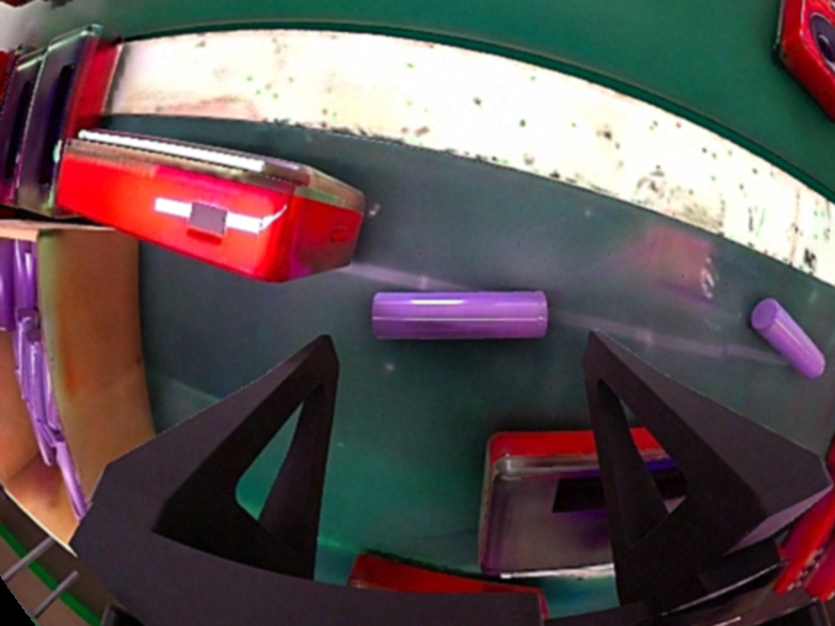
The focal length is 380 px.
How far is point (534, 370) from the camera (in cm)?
15.8
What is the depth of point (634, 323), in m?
0.157
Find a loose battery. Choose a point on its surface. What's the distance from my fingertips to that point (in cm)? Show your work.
Where the fingertips would meet: pixel (460, 350), depth: about 11.2 cm
Loose battery: pixel (509, 322), depth: about 13.8 cm
Ahead = object depth - fingertip depth = 13.8 - 11.2 = 2.6 cm
Right of the fingertips: about 1.8 cm
Down from the fingertips: about -0.5 cm
Straight-line distance = sqrt(ahead^2 + right^2 + down^2) = sqrt(2.6^2 + 1.8^2 + (-0.5)^2) = 3.2 cm
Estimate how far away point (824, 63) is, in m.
0.117
